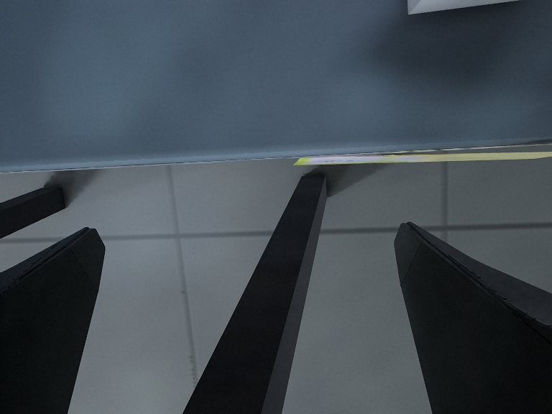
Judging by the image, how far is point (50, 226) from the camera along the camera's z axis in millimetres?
1239

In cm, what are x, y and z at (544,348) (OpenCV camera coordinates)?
(4.0, 2.1, 7.7)

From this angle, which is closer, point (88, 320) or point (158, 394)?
point (88, 320)

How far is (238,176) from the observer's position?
113.8cm

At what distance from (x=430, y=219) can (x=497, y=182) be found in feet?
0.51

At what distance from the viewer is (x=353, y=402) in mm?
1237

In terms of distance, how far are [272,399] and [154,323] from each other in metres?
0.95

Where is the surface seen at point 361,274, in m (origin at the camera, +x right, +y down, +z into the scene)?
(0.193, 0.153, 1.153)

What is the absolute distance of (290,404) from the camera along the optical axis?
1265 mm

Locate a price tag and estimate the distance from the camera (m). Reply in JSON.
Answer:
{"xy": [331, 159], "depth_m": 0.278}

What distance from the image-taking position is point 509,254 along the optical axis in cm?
109.3

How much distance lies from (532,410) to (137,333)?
1289 millimetres

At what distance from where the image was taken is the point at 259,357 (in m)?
0.40

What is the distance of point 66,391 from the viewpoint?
0.13 m

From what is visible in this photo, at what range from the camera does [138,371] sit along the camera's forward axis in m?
1.31

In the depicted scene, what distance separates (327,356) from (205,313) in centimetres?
30.8

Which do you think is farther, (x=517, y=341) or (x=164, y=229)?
(x=164, y=229)

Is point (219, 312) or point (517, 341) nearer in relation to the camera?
point (517, 341)
